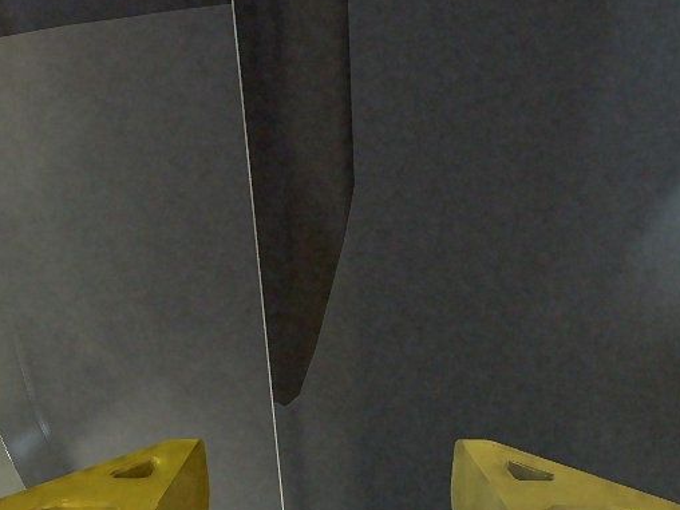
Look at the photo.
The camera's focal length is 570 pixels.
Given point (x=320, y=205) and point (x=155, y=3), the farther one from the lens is point (x=155, y=3).
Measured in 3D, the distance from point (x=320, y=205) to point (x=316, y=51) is 2.1 cm.
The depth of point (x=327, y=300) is 8.5 cm.
